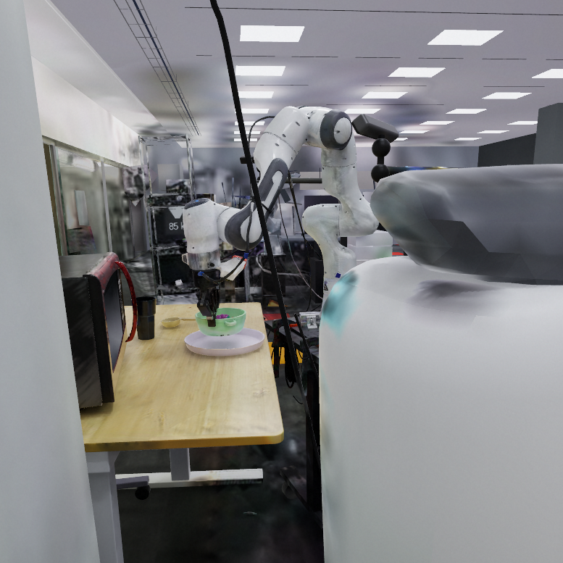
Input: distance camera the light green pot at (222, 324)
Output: 1.35m
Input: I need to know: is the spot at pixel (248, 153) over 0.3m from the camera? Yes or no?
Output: Yes
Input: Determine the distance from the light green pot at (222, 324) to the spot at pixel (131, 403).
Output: 0.40m
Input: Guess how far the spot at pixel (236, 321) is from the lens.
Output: 1.37m
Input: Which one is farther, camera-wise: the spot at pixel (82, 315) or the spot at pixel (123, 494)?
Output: The spot at pixel (123, 494)
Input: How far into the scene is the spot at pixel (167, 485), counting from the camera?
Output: 2.05m
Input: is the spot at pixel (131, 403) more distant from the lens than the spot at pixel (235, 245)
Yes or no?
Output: No
